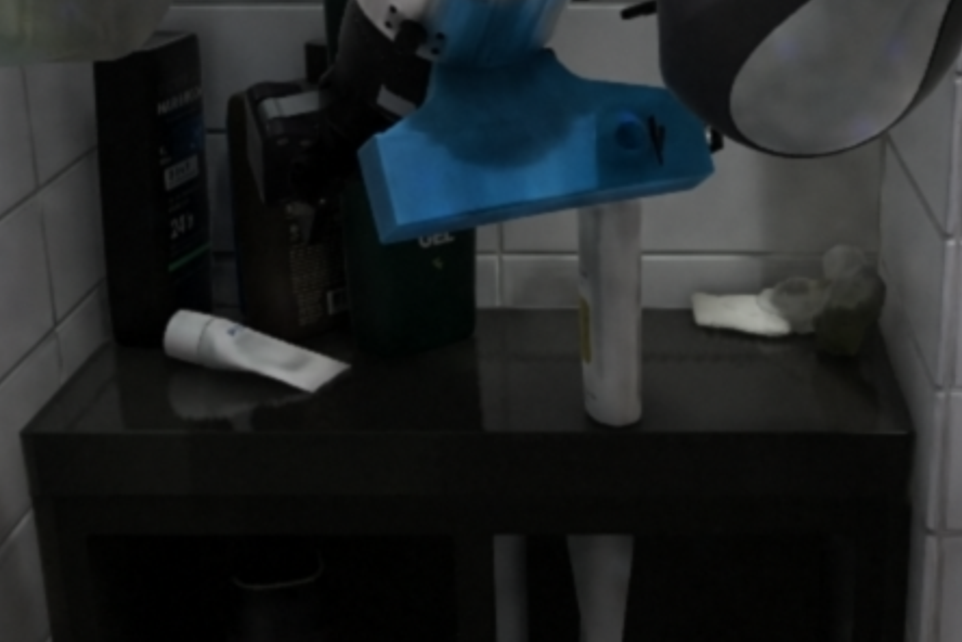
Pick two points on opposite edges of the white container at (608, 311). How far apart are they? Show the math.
Actual span ~ 3.0 cm
Endpoints: (580, 311), (640, 311)
Apparent span = 640 - 580 = 60 px
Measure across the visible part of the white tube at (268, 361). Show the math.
Actual span ~ 7.4 cm
Endpoints: (201, 337), (327, 383)
Apparent span = sqrt((327 - 201)**2 + (383 - 337)**2) = 134 px
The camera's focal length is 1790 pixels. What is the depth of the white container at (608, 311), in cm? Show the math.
Depth = focal length * actual span / apparent span = 1790 * 3.0 / 60 = 89.5 cm
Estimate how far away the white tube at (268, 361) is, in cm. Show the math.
Depth = focal length * actual span / apparent span = 1790 * 7.4 / 134 = 98.9 cm
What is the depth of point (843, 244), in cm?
107.2
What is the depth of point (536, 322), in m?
1.057
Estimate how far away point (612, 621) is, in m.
1.015
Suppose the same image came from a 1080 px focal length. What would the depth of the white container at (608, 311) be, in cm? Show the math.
Depth = focal length * actual span / apparent span = 1080 * 3.0 / 60 = 54.0 cm
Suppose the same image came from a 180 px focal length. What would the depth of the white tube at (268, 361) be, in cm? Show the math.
Depth = focal length * actual span / apparent span = 180 * 7.4 / 134 = 9.9 cm
